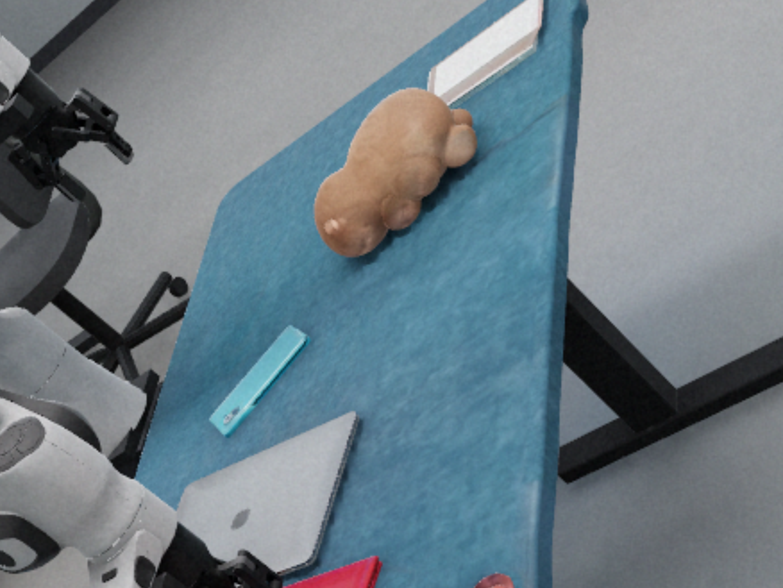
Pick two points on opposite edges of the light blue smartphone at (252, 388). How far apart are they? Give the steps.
Actual size ≈ 16.3 cm
Opposite edges: (218, 429), (300, 332)
Size in the image = √((300 - 218)² + (429 - 332)²) = 127 px
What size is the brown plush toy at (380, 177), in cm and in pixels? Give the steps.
Actual size ≈ 22.6 cm
Opposite edges: (323, 241), (447, 105)
Size in the image = √((447 - 323)² + (241 - 105)²) = 184 px
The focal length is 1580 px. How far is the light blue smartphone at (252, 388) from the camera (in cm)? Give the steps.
Distance from the camera = focal length × actual size / size in the image = 1580 × 16.3 / 127 = 202.8 cm
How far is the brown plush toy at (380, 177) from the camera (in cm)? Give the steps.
Distance from the camera = focal length × actual size / size in the image = 1580 × 22.6 / 184 = 194.1 cm
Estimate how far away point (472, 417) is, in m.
1.615
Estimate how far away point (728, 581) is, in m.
2.267
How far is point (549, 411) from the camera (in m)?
1.537
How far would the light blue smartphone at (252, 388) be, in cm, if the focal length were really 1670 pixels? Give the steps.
Distance from the camera = focal length × actual size / size in the image = 1670 × 16.3 / 127 = 214.3 cm
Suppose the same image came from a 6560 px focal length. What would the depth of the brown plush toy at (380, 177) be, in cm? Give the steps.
Distance from the camera = focal length × actual size / size in the image = 6560 × 22.6 / 184 = 805.7 cm
